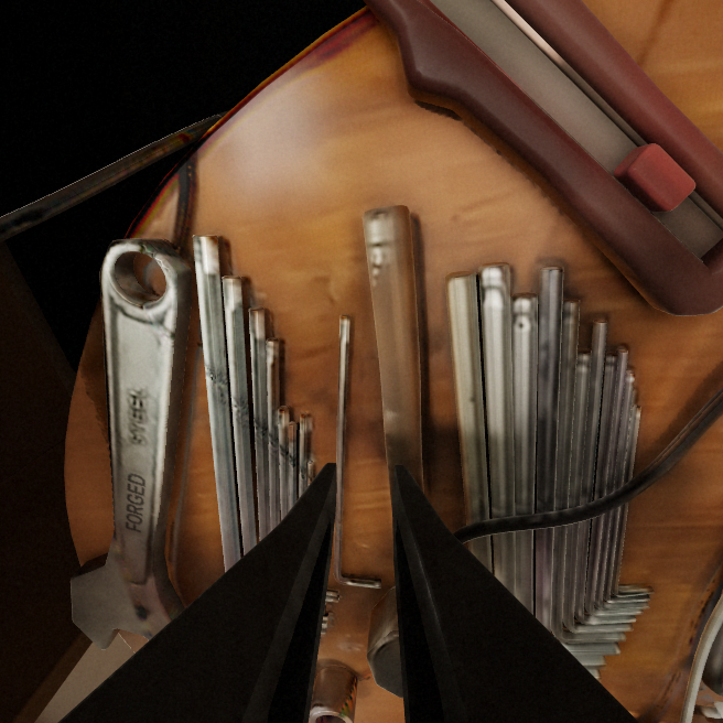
Q1. How far from the hex key at column 370, row 582 is the wrench at column 140, row 589 (mm)?
A1. ~117 mm.

Q2. Check whether the distance from the camera to the wrench at column 140, row 589 is below 80 mm. Reply YES or NO.
A2. NO.

Q3. Tell me the distance between the camera and the red utility knife at column 699, row 239. (Unit: mm)
A3. ~93 mm.

Q4. Compute the depth of the hex key at column 370, row 582 in camera coordinates. (Unit: mm)
A4. ~177 mm.

Q5. How much further from the camera does the point at column 39, row 69 appear to be than the point at column 207, row 162 (mm)?
A5. ~319 mm.

Q6. Please tell me the depth of the brownish metal rod at column 385, row 246 as seen from the camera. (Unit: mm)
A6. ~97 mm.

